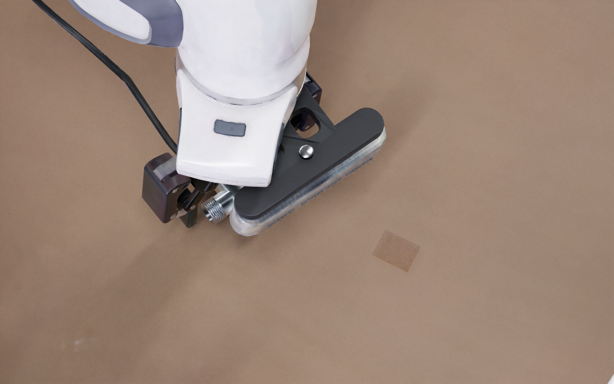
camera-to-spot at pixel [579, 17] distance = 1.9m
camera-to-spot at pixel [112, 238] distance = 1.8m
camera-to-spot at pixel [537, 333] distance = 1.8m
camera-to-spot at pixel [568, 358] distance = 1.8m
